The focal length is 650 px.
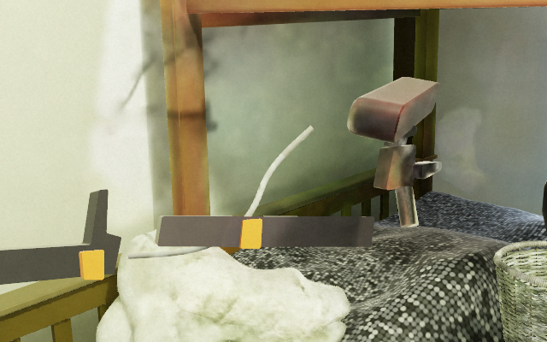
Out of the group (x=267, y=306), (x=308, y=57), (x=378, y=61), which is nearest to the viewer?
(x=267, y=306)

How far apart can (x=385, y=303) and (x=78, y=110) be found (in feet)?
2.382

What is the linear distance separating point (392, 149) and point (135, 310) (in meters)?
0.781

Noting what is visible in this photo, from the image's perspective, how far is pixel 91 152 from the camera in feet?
4.516

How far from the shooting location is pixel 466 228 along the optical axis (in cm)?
187.9

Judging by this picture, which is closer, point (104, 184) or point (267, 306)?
point (267, 306)

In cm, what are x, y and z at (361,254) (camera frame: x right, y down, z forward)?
(18.9, 18.0, 140.2)

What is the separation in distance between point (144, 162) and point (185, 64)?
0.275m

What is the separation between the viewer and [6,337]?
113.7cm

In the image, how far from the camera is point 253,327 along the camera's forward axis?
114.9 centimetres

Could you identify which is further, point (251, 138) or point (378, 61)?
point (378, 61)

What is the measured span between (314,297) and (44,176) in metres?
0.592

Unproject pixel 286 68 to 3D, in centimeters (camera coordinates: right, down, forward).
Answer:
(3.7, -28.2, 179.2)

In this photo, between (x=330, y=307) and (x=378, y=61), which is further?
(x=378, y=61)

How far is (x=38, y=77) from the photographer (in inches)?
49.84

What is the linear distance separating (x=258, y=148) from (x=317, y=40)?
0.375 m

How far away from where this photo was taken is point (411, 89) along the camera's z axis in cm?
53.6

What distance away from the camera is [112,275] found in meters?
1.285

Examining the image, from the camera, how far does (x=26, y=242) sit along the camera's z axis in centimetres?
129.9

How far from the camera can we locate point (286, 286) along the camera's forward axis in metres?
1.183

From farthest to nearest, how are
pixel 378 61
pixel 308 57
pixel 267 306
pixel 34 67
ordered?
pixel 378 61, pixel 308 57, pixel 34 67, pixel 267 306

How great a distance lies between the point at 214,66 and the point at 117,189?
391 mm

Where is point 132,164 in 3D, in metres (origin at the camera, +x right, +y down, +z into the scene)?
(-0.318, -0.014, 1.459)
